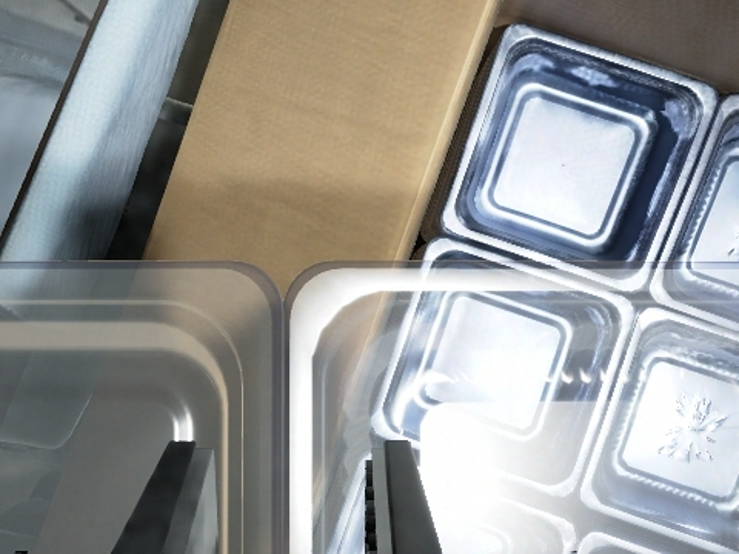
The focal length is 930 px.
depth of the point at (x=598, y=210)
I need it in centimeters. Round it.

47 cm

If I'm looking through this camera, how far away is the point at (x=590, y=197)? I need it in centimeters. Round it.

47 cm

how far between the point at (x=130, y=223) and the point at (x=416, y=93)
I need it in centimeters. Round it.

93 cm

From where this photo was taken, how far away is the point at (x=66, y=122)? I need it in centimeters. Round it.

50 cm

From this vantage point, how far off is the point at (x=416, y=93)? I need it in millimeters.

298 mm

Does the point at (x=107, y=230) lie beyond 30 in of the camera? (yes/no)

no

